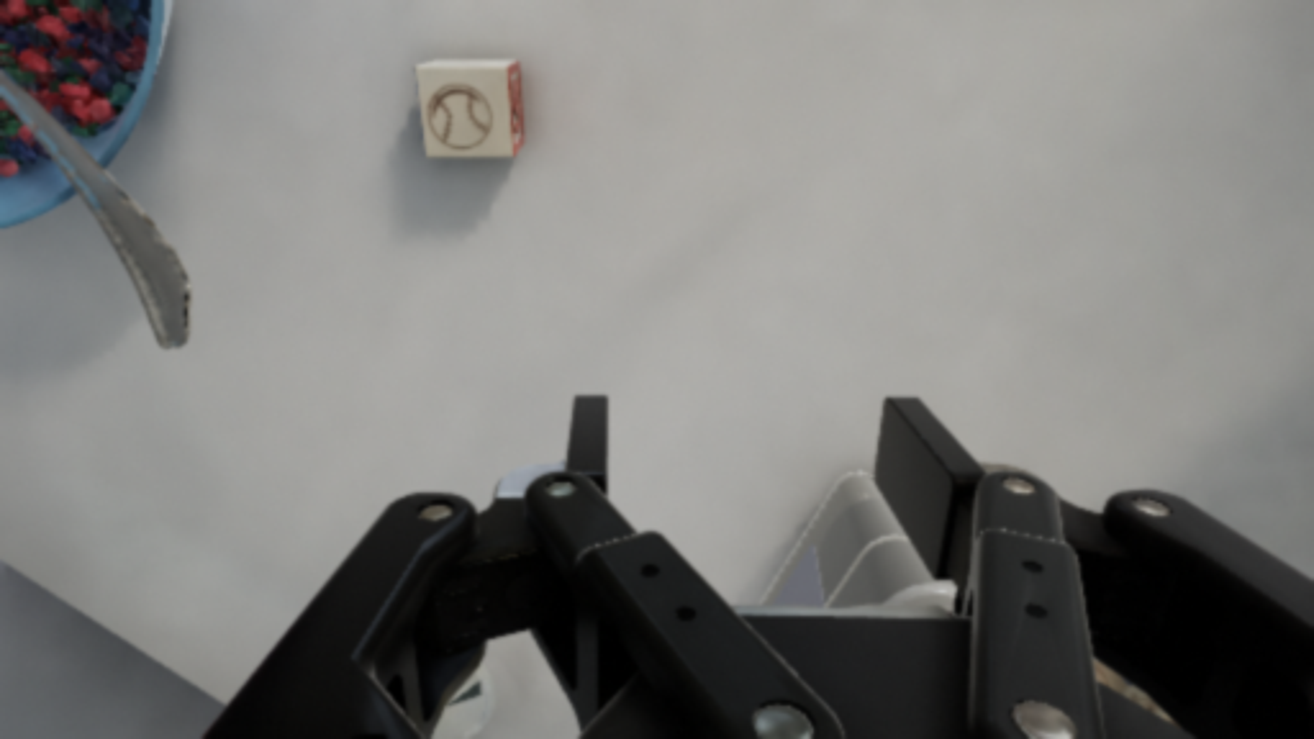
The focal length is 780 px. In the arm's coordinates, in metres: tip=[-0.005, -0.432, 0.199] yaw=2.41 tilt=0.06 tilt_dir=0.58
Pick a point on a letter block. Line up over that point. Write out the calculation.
Letter block: at (481, 116)
Going straight down, the gripper lands at: (691, 241)
Gap right in the picture ≈ -0.074 m
Gap up in the picture ≈ 0.050 m
Picture right, in the arm's axes = (cos(yaw), sin(yaw)) = (cos(2.41), sin(2.41)) = (-0.744, 0.668)
Picture up, in the arm's axes = (-sin(yaw), cos(yaw)) = (-0.668, -0.744)
Move = gap right * picture right + gap up * picture up = -0.074 * (-0.744, 0.668) + 0.050 * (-0.668, -0.744) = (0.022, -0.087) m
New position = tip + move = (-0.005, -0.432) + (0.022, -0.087) = (0.017, -0.519) m
Distance to move = sqrt(0.022^2 + (-0.087)^2) = 0.090 m
Already lined up (within 0.02 m)? 0.090 >= 0.02, so no
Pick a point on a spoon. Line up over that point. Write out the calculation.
Spoon: at (137, 255)
Going straight down, the gripper lands at: (691, 241)
Gap right in the picture ≈ -0.153 m
Gap up in the picture ≈ 0.022 m
Picture right, in the arm's axes = (cos(yaw), sin(yaw)) = (cos(2.41), sin(2.41)) = (-0.744, 0.668)
Picture up, in the arm's axes = (-sin(yaw), cos(yaw)) = (-0.668, -0.744)
Move = gap right * picture right + gap up * picture up = -0.153 * (-0.744, 0.668) + 0.022 * (-0.668, -0.744) = (0.099, -0.119) m
New position = tip + move = (-0.005, -0.432) + (0.099, -0.119) = (0.094, -0.551) m
Distance to move = sqrt(0.099^2 + (-0.119)^2) = 0.155 m
Already lined up (within 0.02 m)? 0.155 >= 0.02, so no
